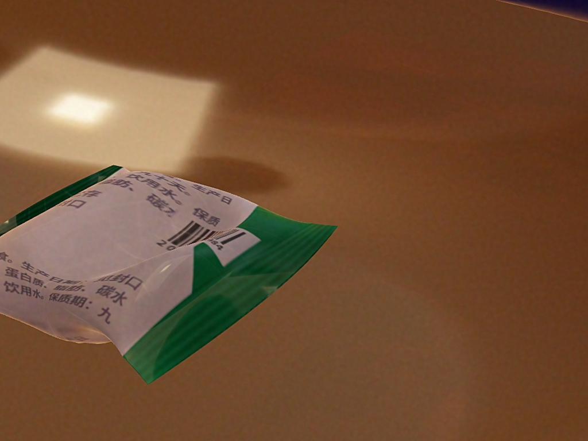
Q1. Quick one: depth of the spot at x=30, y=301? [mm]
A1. 285 millimeters

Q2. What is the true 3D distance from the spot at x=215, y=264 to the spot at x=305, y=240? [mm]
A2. 27 millimeters

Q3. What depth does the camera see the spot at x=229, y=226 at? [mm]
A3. 299 millimeters

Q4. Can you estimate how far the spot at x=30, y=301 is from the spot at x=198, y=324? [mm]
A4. 42 millimeters

